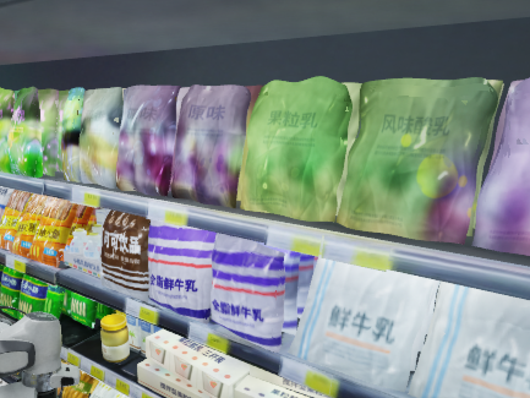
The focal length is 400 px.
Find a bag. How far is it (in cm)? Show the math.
Location: (402, 134)
Edge pixels: (403, 237), (431, 79)
Apparent span = sqrt((431 - 403)^2 + (237 - 79)^2) = 160 px
Real span ≈ 21.3 cm
Distance = focal length * real span / apparent span = 400 * 21.3 / 160 = 53.2 cm
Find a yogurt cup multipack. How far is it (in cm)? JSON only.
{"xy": [251, 397], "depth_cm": 76.9}
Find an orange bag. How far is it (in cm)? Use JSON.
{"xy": [59, 212], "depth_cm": 105.5}
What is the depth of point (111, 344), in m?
1.016
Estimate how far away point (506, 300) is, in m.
0.500
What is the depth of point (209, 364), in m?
0.862
